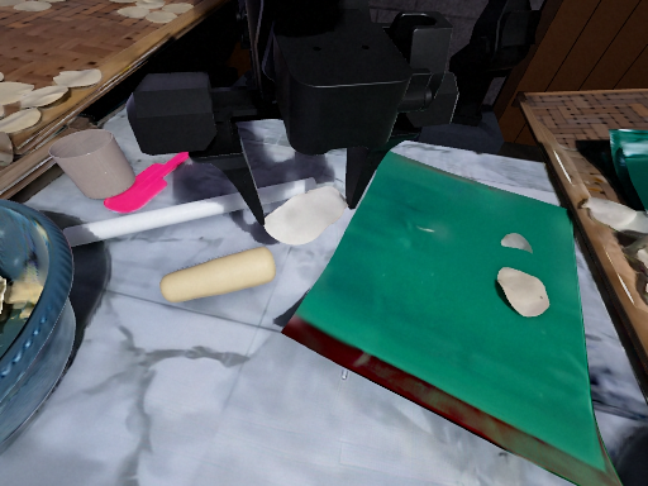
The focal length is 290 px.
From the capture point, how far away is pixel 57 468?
19.1cm

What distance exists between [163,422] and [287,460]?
0.309 feet

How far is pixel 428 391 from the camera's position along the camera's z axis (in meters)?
0.212

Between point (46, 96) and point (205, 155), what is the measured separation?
14.93 inches

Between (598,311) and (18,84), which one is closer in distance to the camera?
(598,311)

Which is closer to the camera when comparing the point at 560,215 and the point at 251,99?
the point at 251,99

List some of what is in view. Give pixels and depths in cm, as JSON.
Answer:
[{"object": "off-white disc", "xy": [287, 227], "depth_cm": 22.5}, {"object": "pink spatula", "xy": [139, 191], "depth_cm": 36.1}, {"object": "woven tray", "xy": [66, 27], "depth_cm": 50.3}, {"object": "white rolling pin", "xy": [167, 219], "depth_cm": 31.9}, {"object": "green mat", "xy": [456, 342], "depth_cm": 25.9}, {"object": "dough disc", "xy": [160, 15], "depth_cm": 56.0}]

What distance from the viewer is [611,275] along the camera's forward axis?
304mm

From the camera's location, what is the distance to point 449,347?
0.255 metres

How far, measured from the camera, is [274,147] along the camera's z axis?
44.6 centimetres

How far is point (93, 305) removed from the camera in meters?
0.265

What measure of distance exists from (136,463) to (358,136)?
0.821 ft

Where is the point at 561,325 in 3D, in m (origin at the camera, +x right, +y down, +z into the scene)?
(0.225, 0.079, 0.275)

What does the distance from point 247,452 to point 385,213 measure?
276 millimetres

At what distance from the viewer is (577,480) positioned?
0.590 ft

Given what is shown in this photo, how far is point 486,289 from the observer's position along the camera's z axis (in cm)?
29.8

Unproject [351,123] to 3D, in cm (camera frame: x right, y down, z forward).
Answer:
(1.1, -4.8, 11.5)

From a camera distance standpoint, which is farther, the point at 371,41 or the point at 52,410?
the point at 52,410
